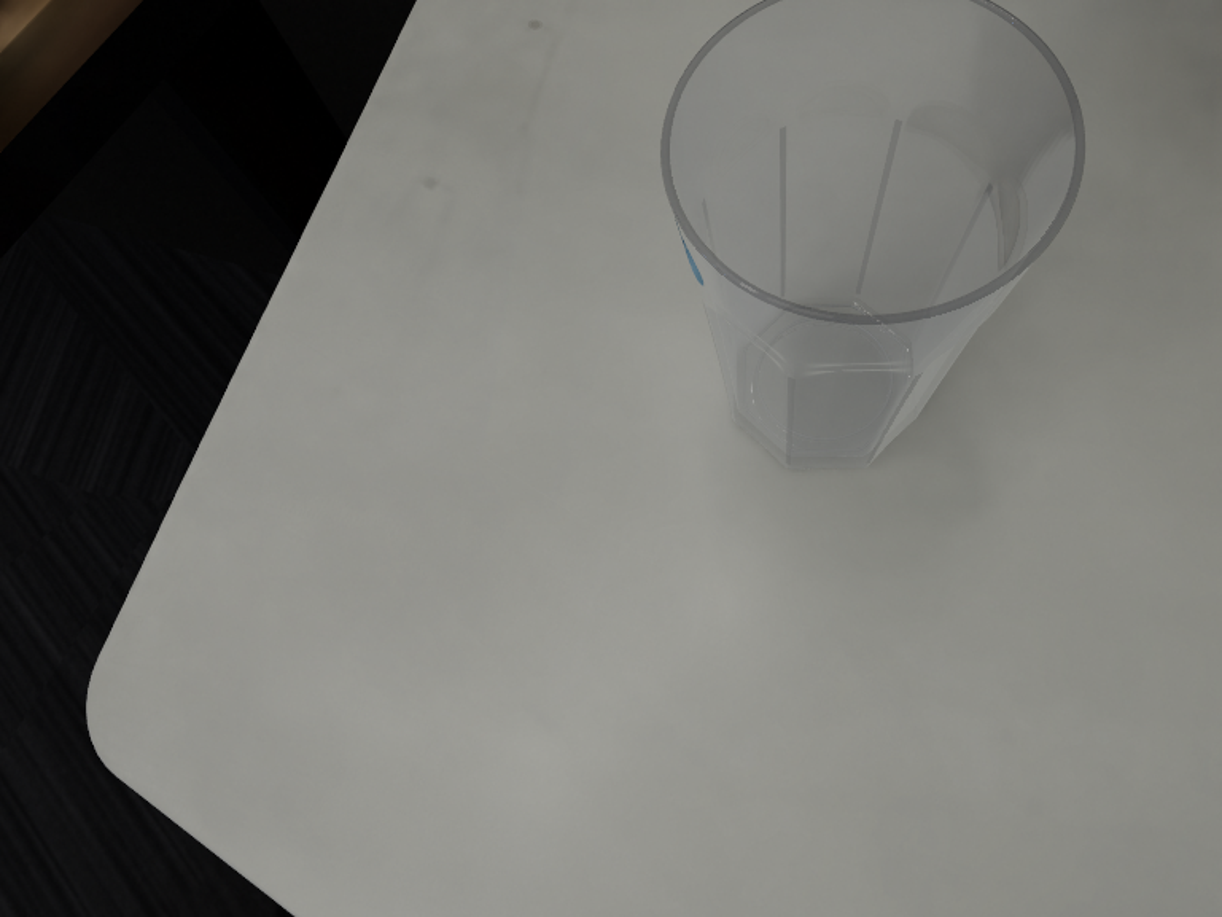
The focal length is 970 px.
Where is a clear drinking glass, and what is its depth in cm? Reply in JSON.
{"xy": [861, 204], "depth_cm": 30.8}
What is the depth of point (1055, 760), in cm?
30.8
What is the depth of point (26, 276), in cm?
133.1
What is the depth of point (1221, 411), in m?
0.336
